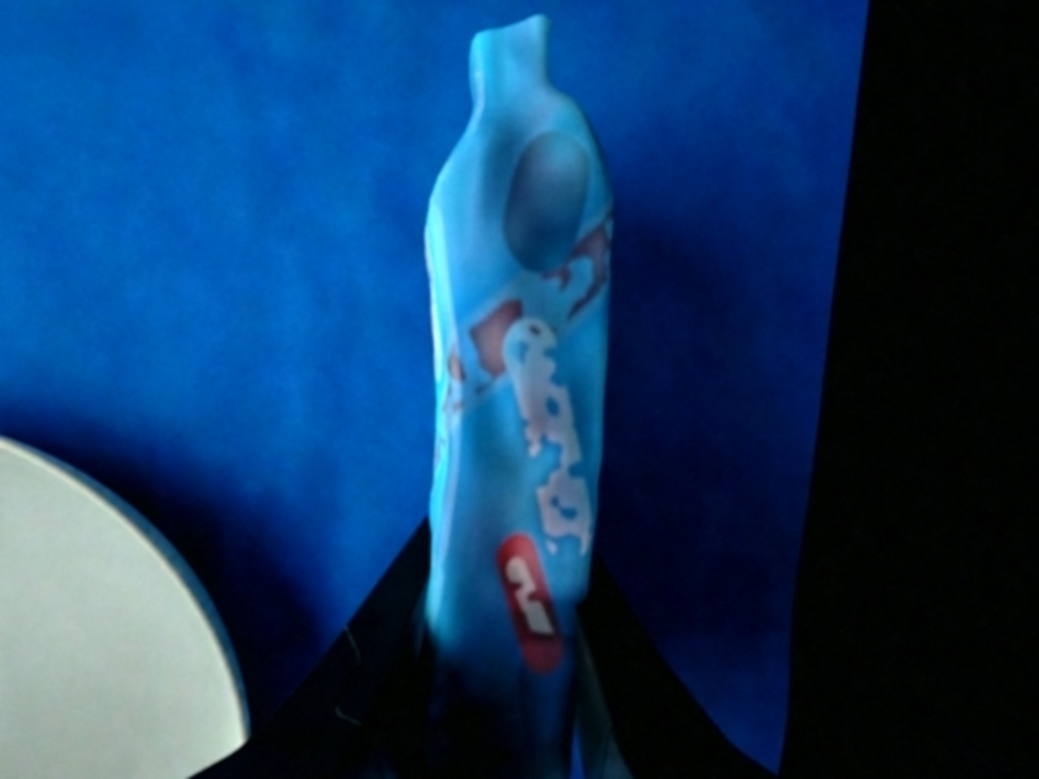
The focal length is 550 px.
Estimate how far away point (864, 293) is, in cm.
17.2
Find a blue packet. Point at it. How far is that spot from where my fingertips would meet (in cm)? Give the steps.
Where the fingertips would meet: at (492, 530), depth ≈ 12.9 cm
Blue packet: at (504, 642), depth ≈ 9.9 cm
Forward = object depth − fingertip depth = 9.9 − 12.9 = -3.0 cm
Right of the fingertips ≈ 0.4 cm
Down from the fingertips ≈ 1.3 cm
Distance = √(forward² + right² + down²) = √((-3.0)² + 0.4² + 1.3²) = 3.3 cm
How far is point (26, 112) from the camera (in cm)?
16.1
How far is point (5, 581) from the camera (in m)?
0.18
